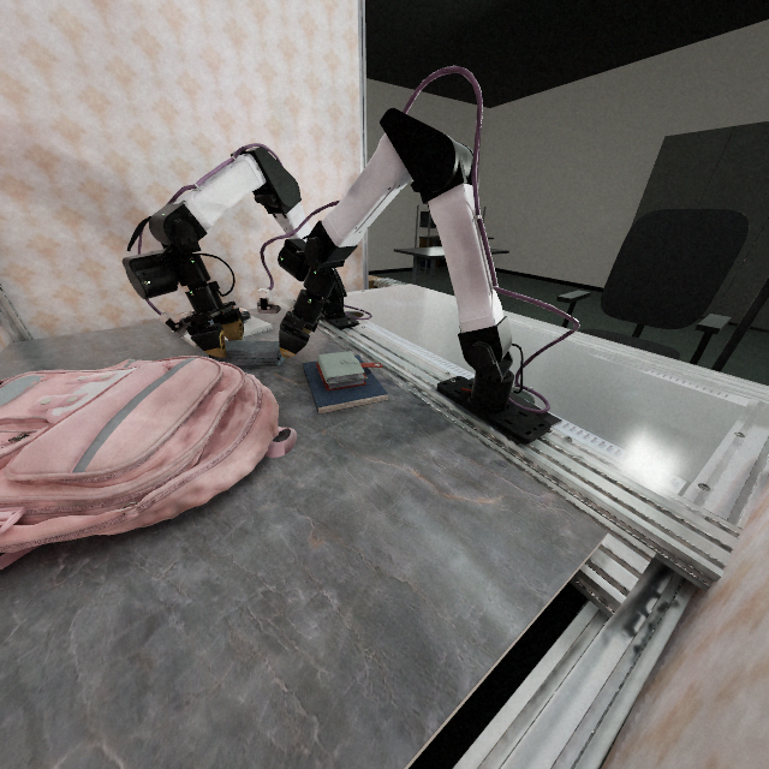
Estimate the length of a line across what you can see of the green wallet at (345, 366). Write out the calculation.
True span: about 7.5 cm
Edges: (321, 370), (360, 364)
Apparent span = sqrt((360 - 321)^2 + (370 - 364)^2) = 39 px
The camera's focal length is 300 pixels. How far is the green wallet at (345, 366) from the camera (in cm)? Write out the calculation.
Distance from the camera = focal length * true span / apparent span = 300 * 7.5 / 39 = 57.7 cm
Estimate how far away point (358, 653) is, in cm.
23.6
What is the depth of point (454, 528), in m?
0.33
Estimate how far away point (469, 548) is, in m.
0.31
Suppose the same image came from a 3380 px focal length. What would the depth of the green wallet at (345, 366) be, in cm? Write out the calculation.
Distance from the camera = focal length * true span / apparent span = 3380 * 7.5 / 39 = 650.0 cm
